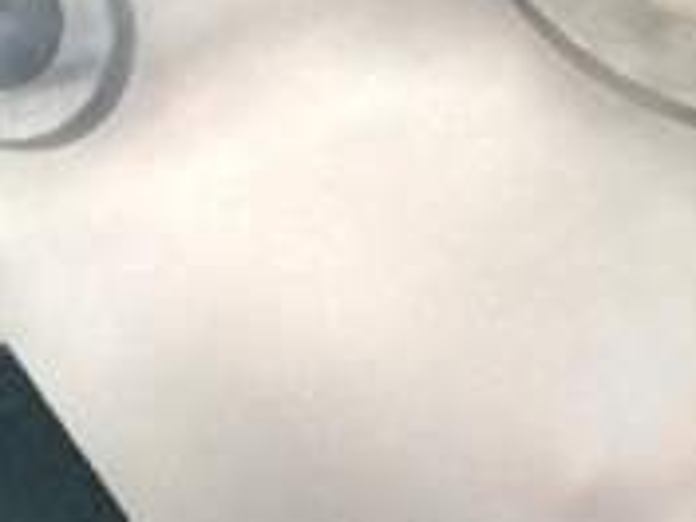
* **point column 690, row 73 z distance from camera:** 13 cm
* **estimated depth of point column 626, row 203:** 14 cm
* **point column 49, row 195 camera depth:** 17 cm
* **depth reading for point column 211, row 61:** 17 cm
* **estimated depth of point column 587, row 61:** 14 cm
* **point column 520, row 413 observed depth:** 15 cm
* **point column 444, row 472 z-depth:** 15 cm
